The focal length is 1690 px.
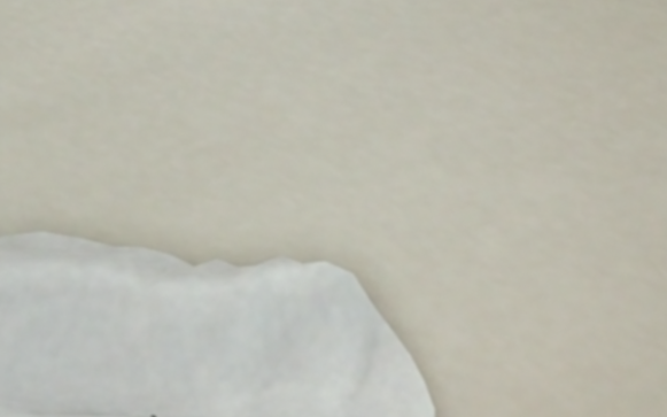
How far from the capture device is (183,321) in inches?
9.96

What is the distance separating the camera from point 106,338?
254mm

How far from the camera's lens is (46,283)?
0.258m

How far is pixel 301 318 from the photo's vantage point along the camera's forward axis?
255mm

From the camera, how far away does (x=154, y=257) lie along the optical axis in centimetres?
27.1

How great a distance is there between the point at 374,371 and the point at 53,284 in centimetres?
5.1

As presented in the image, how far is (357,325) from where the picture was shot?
255mm

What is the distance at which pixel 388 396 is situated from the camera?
0.810 ft

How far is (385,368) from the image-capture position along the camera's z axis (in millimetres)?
251

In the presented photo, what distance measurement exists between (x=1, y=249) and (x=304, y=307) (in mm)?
50

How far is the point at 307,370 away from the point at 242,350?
0.010m

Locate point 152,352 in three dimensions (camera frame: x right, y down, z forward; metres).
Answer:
(-0.027, 0.021, 0.252)

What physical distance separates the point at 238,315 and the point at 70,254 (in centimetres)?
3.0

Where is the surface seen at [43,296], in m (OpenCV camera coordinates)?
(-0.044, 0.013, 0.257)

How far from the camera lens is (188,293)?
25.5 cm

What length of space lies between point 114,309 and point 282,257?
0.027 m

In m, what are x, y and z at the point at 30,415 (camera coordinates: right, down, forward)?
(-0.043, 0.030, 0.242)

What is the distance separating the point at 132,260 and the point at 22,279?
18 millimetres
